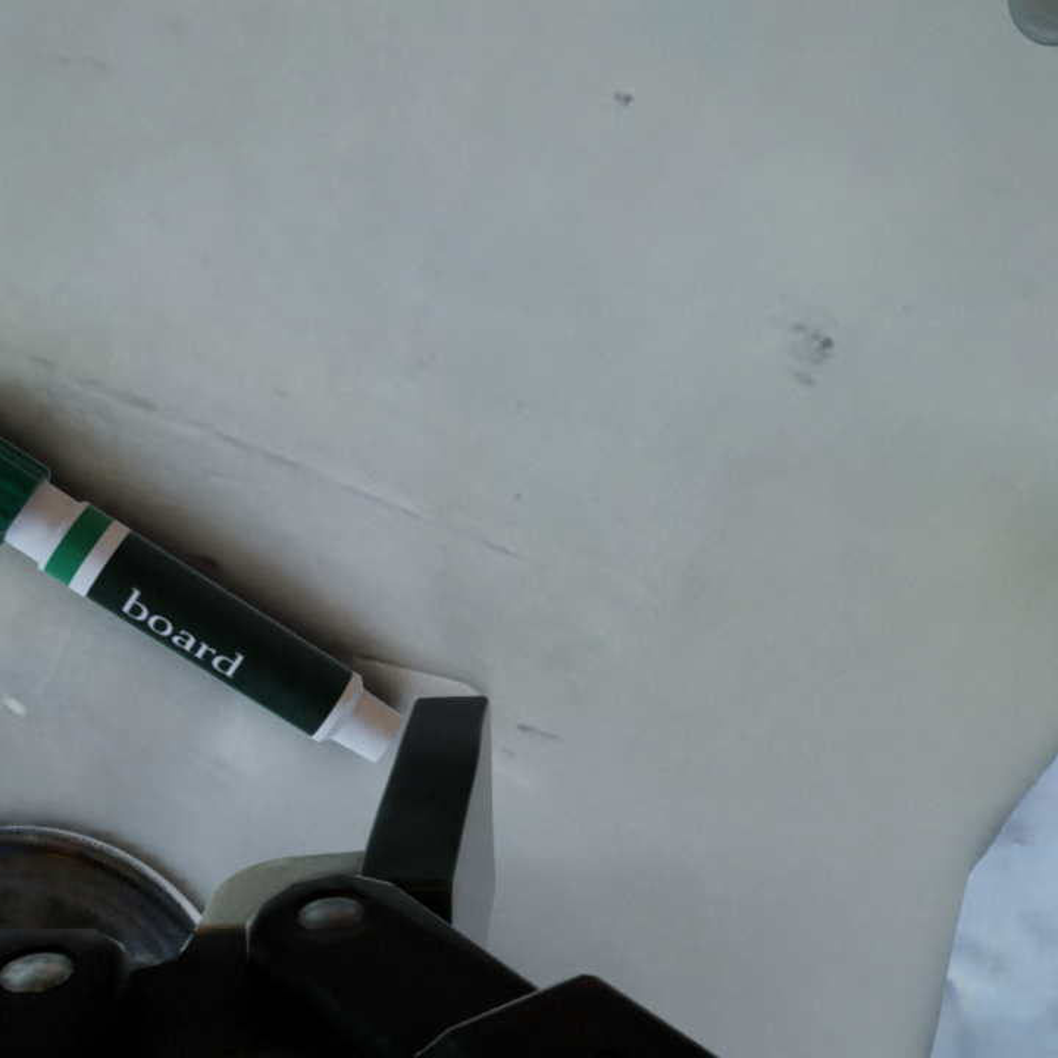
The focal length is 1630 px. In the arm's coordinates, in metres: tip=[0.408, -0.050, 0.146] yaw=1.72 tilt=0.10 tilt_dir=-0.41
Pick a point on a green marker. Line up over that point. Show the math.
Green marker: at (228, 647)
Going straight down, the gripper lands at: (811, 306)
Error right in the picture ~ -0.122 m
Error up in the picture ~ -0.072 m
Picture right, in the arm's axes = (cos(yaw), sin(yaw)) = (cos(1.72), sin(1.72)) = (-0.149, 0.989)
Picture up, in the arm's axes = (-sin(yaw), cos(yaw)) = (-0.989, -0.149)
Move = error right * picture right + error up * picture up = -0.122 * (-0.149, 0.989) + (-0.072) * (-0.989, -0.149) = (0.089, -0.110) m
Target = tip + move = (0.408, -0.050) + (0.089, -0.110) = (0.497, -0.160) m
Length of the move = sqrt(0.089**2 + (-0.110)**2) = 0.141 m
Lined up already (within 0.02 m)? 0.141 >= 0.02, so no
